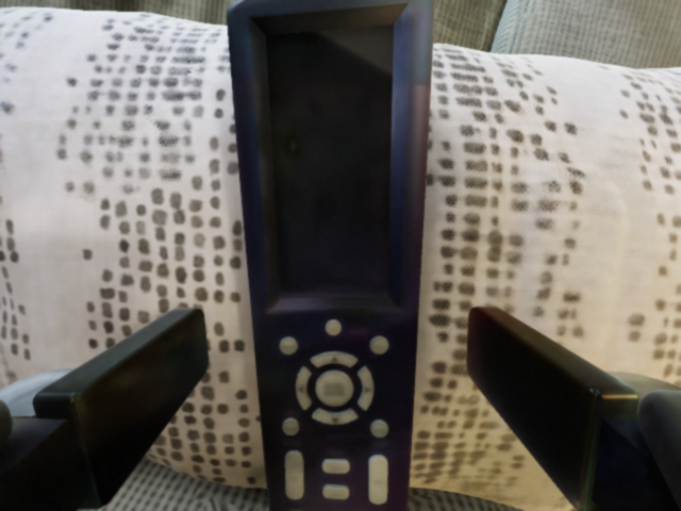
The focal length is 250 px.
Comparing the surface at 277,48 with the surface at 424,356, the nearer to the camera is the surface at 277,48.
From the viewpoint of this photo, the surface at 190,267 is 103 millimeters away.
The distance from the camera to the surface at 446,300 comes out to 95 millimeters.
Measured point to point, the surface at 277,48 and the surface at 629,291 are 155 millimeters apart.
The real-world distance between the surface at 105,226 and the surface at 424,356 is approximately 142 millimeters.
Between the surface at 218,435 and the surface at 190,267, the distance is 79 millimeters.
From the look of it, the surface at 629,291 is 97 millimeters from the camera.
